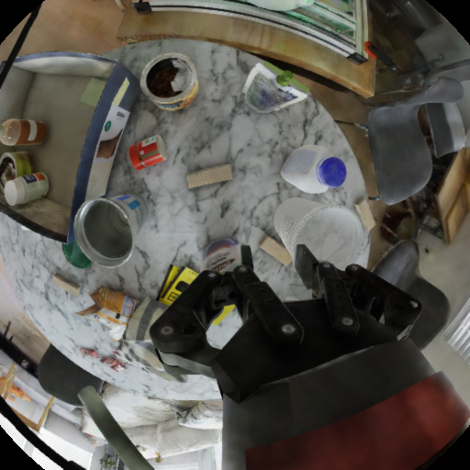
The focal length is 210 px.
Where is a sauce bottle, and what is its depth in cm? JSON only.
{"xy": [27, 134], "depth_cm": 20.7}
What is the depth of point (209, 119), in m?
0.312
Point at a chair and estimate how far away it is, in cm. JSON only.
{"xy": [395, 176], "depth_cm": 69.3}
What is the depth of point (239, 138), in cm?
32.9
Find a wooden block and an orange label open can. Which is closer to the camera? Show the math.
Wooden block: at (191, 179), depth ≈ 33.0 cm
Orange label open can: at (184, 77), depth ≈ 25.9 cm
Depths: 25.9 < 33.0
Answer: orange label open can
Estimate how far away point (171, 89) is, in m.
0.275
